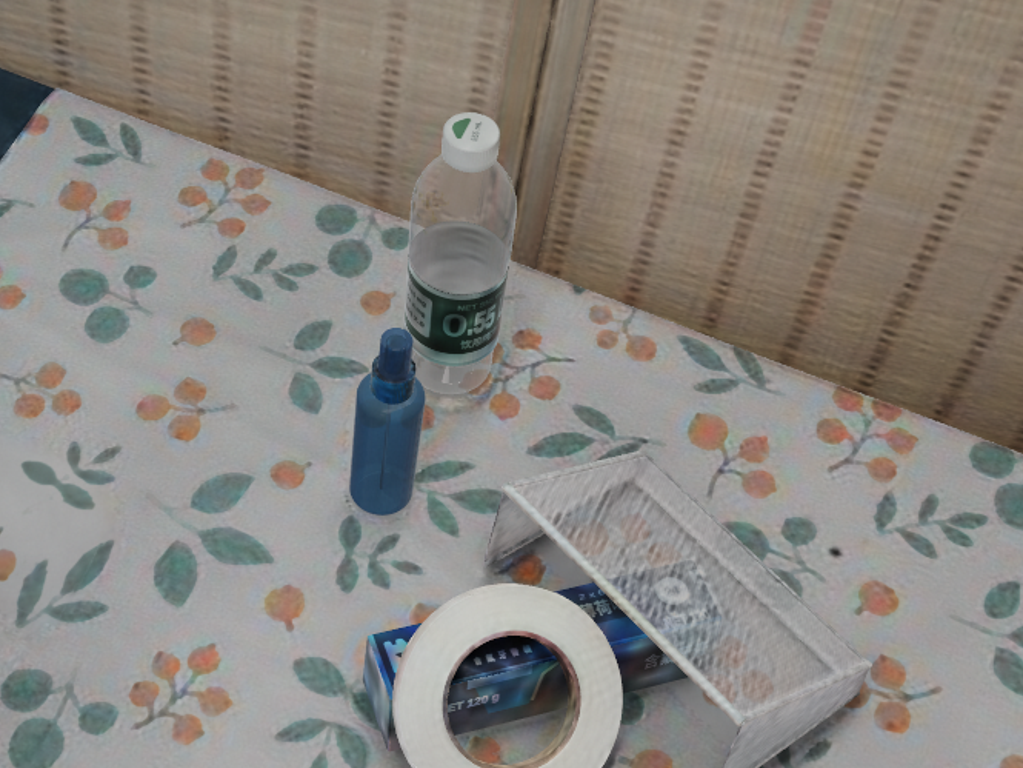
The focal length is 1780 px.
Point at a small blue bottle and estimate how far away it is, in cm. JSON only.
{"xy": [373, 454], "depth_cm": 109.5}
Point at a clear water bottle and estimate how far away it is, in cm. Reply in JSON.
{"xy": [445, 230], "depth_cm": 105.9}
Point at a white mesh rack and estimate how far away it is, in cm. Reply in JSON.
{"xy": [768, 691], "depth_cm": 98.9}
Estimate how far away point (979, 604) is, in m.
1.12
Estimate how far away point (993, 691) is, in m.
1.08
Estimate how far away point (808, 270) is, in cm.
137.1
